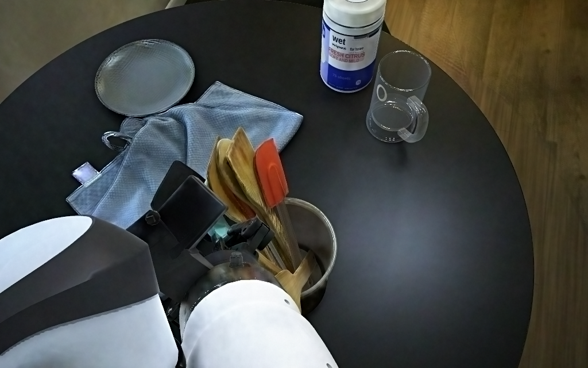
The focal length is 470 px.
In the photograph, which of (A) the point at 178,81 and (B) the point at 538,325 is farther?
(B) the point at 538,325

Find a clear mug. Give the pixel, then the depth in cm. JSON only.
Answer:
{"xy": [386, 112], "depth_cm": 82.2}

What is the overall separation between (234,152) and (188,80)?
0.445m

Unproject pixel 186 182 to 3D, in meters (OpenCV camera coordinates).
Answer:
(-0.083, -0.001, 0.363)

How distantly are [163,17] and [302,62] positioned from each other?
1.115 ft

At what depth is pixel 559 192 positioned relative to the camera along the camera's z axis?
167.7 centimetres

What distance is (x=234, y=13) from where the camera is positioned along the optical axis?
1061 mm

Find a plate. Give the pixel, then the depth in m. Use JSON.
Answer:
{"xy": [165, 79], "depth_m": 0.970}

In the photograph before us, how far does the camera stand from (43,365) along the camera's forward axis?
200 millimetres

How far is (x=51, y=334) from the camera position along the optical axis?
0.658 feet

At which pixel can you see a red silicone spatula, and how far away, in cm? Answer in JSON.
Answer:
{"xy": [264, 168], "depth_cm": 62.4}

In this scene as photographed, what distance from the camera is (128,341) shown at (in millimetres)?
228

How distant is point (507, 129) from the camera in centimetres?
180.6

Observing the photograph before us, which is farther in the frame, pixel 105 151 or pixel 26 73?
pixel 26 73

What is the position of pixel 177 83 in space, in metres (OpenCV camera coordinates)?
(-0.240, -0.207, 0.965)

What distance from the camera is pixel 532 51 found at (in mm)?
1990

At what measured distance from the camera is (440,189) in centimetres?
84.4

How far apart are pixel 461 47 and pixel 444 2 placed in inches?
10.83

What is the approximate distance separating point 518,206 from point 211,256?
62.3cm

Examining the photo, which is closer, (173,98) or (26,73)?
(173,98)
